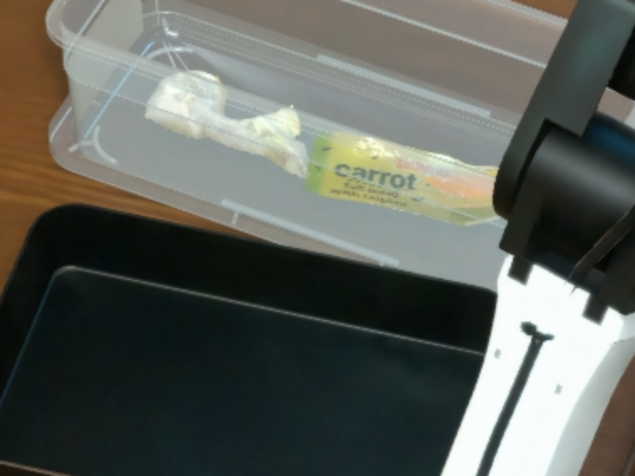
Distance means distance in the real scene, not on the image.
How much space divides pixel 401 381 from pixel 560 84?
1.482 feet

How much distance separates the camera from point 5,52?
8.132 feet

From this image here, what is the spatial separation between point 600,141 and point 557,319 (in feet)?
0.26

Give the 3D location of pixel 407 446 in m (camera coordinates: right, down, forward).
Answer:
(0.047, 0.109, 2.280)

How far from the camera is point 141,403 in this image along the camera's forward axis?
2297mm

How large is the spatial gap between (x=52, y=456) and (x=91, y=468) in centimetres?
2.2

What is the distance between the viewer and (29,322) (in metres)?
2.33

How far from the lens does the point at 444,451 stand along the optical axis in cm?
227.9

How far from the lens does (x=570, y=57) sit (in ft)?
6.19

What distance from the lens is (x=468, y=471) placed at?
193.1 cm

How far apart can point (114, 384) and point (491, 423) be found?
42.6 centimetres

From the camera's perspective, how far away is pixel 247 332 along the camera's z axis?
2333mm

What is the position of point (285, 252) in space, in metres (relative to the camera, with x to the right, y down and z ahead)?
(-0.017, 0.008, 2.318)

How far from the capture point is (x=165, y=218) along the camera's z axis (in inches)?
94.21

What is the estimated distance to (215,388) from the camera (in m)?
2.31

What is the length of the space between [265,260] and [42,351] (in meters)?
0.13

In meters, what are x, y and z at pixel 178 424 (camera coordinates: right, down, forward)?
(-0.073, 0.098, 2.287)

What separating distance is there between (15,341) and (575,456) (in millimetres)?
467
